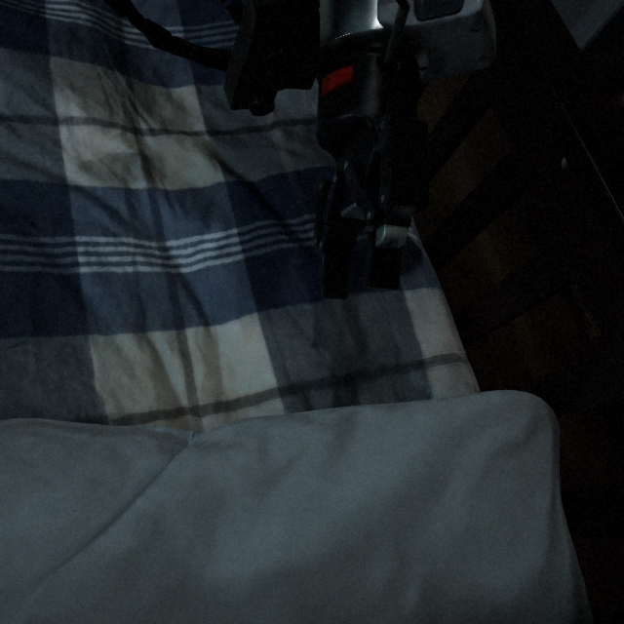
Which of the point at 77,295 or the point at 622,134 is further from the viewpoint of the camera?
the point at 77,295

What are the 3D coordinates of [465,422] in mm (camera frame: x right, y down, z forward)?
(116, 83, 354)

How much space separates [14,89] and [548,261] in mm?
533

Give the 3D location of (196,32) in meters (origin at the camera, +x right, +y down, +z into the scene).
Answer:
(-0.148, -0.357, 0.599)

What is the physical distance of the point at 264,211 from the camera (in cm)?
49.0

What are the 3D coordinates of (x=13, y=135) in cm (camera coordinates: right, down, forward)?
(-28.9, -17.1, 45.3)

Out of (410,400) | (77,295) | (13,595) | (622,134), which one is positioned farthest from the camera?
(410,400)

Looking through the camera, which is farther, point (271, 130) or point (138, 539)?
point (271, 130)

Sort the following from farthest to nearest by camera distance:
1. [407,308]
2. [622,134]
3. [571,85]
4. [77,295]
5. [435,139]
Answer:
1. [435,139]
2. [407,308]
3. [77,295]
4. [571,85]
5. [622,134]

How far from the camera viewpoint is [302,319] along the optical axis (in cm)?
44.5

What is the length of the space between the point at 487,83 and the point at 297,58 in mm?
211

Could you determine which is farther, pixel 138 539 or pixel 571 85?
pixel 571 85

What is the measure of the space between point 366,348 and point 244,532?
0.702 ft

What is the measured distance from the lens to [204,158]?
1.678 feet

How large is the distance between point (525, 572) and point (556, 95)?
34.7 centimetres

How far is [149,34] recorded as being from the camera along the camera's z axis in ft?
1.253

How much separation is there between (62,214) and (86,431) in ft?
0.709

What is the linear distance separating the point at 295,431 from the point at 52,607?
168 millimetres

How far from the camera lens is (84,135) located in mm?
481

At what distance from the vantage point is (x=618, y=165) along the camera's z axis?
32.4cm

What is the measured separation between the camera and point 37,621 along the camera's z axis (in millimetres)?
234

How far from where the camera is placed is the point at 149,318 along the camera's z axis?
16.82 inches

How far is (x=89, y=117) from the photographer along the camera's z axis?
19.08 inches
